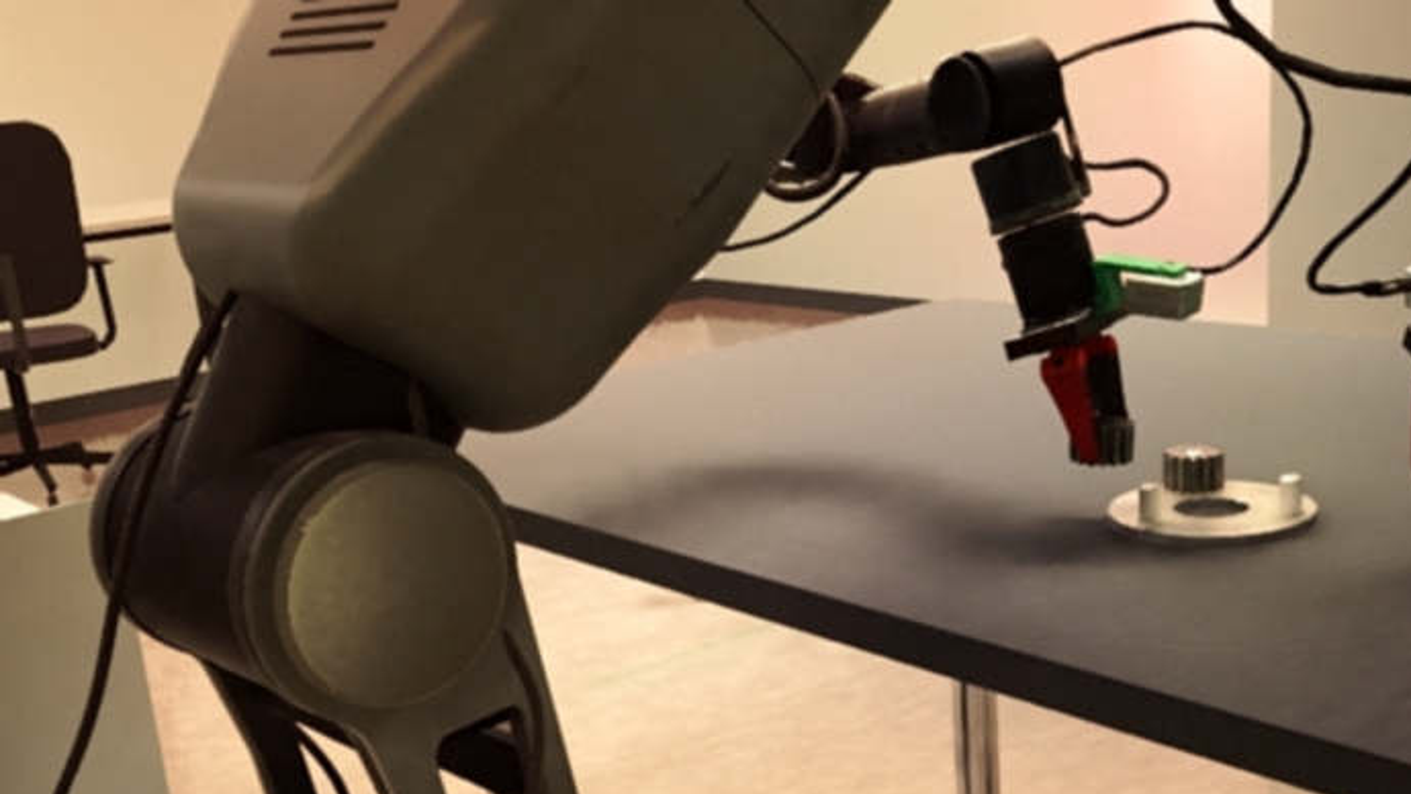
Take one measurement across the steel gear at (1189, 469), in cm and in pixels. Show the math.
Actual size ≈ 4.1 cm
Edges: (1164, 469), (1224, 469)
Size in pixels = 1224 - 1164 = 60 px
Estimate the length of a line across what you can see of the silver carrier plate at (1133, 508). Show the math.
Actual size ≈ 13.8 cm
Edges: (1108, 520), (1316, 507)
Size in pixels = sqrt((1316 - 1108)^2 + (520 - 507)^2) = 208 px
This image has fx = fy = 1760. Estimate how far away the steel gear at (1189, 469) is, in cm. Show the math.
Distance from the camera = focal length * actual size / size in pixels = 1760 * 4.1 / 60 = 120.3 cm
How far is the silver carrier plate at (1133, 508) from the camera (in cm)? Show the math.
Distance from the camera = focal length * actual size / size in pixels = 1760 * 13.8 / 208 = 116.8 cm
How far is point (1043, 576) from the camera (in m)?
1.10
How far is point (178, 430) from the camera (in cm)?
80.3
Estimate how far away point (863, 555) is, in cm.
117.2
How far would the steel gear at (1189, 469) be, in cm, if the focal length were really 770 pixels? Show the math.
Distance from the camera = focal length * actual size / size in pixels = 770 * 4.1 / 60 = 52.6 cm
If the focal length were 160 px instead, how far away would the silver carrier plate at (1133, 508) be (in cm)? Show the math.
Distance from the camera = focal length * actual size / size in pixels = 160 * 13.8 / 208 = 10.6 cm
